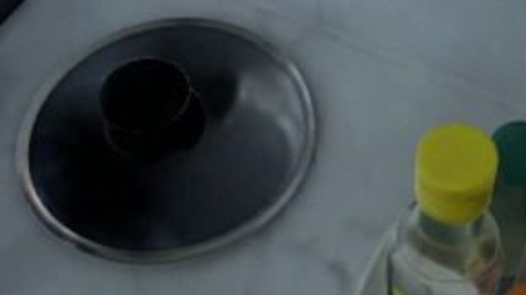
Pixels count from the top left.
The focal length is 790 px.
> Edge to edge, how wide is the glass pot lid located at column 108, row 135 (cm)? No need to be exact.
19 cm
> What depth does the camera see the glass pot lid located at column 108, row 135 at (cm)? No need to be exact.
49 cm
